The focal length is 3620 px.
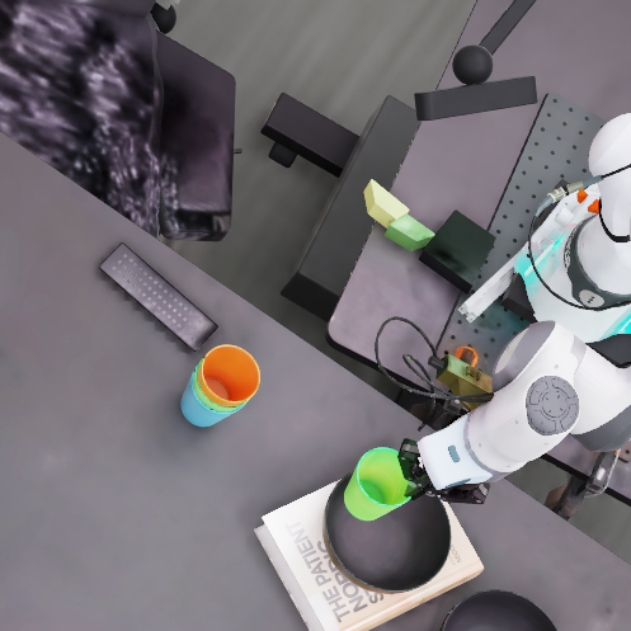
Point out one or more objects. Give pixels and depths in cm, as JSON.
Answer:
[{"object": "green cup", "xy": [385, 478], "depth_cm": 454.3}, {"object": "black remote control", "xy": [191, 324], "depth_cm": 469.9}, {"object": "black box", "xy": [447, 248], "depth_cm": 482.2}]

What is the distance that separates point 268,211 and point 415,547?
3.730 ft

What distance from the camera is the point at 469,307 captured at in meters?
4.810

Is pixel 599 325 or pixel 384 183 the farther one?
pixel 384 183

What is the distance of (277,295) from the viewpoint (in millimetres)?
5619

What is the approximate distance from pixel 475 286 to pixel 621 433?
0.615m

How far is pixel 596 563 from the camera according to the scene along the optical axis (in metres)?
4.790

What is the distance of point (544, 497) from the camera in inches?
222.36

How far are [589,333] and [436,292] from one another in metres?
0.213

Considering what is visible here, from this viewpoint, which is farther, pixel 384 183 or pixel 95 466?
pixel 384 183

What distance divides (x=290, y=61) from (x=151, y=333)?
118.9 cm

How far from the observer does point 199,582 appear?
4581 mm

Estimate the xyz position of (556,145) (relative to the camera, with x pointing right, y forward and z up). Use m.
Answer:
(0.331, 4.971, 0.233)

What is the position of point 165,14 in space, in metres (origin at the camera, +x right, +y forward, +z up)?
(-0.204, 4.931, 0.409)

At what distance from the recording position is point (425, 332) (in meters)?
4.807

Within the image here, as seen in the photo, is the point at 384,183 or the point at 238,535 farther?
the point at 384,183

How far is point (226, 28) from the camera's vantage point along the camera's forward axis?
576.8 cm

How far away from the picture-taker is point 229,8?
227.71 inches
